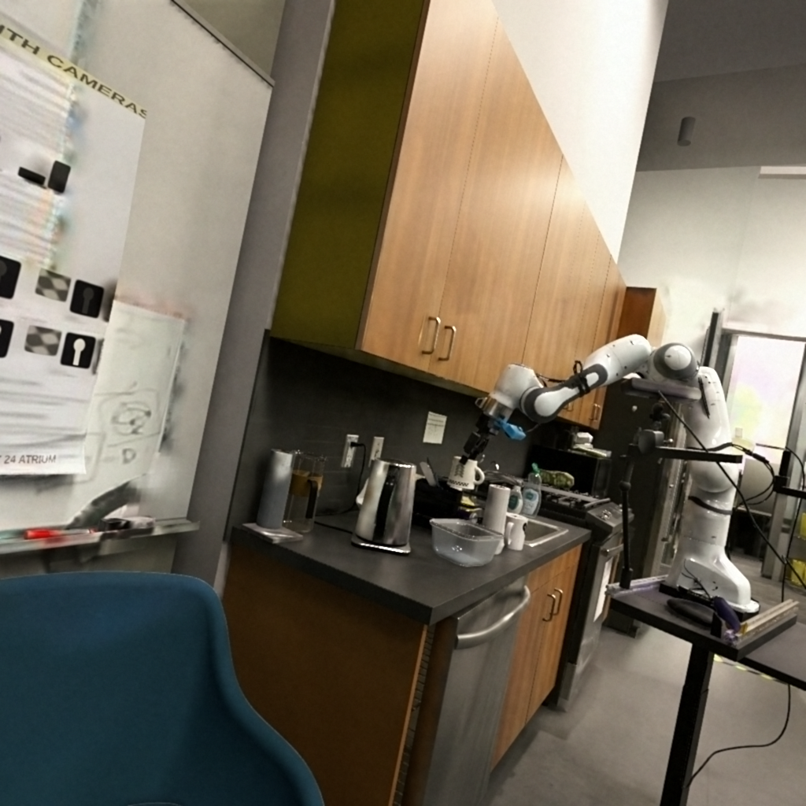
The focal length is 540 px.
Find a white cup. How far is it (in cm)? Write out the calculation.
Location: (460, 480)
Endpoints: (451, 469), (483, 478)
Size in pixels = √((483 − 451)² + (478 − 469)²) = 33 px
Real size ≈ 10.2 cm
Depth = focal length × real size ÷ size in pixels = 540 × 10.2 ÷ 33 = 166.9 cm
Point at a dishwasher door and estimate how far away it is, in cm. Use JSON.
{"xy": [466, 740], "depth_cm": 140.3}
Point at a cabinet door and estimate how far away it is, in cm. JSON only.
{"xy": [453, 30], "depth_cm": 138.1}
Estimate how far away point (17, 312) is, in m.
1.03
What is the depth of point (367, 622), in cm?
120.9
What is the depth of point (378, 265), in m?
1.27
